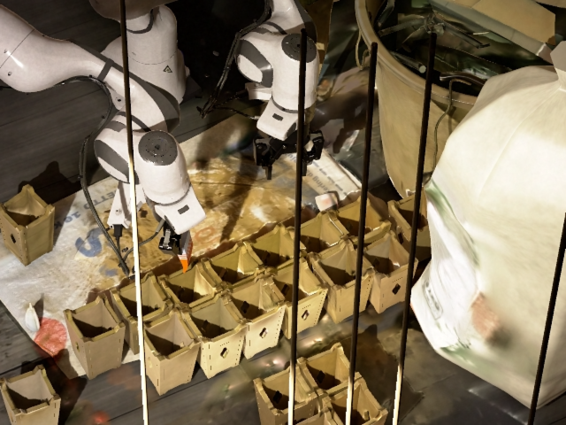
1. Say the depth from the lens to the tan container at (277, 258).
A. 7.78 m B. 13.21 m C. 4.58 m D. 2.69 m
C. 4.58 m
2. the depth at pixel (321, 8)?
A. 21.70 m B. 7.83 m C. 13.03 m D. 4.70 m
D. 4.70 m
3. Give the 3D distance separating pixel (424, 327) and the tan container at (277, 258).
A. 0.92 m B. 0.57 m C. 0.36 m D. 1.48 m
C. 0.36 m
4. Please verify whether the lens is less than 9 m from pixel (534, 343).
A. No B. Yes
B. Yes
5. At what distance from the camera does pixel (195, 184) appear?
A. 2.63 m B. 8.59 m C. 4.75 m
C. 4.75 m
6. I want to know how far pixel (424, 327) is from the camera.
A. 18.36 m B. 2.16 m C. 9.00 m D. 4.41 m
D. 4.41 m
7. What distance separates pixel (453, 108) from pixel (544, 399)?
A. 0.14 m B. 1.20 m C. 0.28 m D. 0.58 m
D. 0.58 m
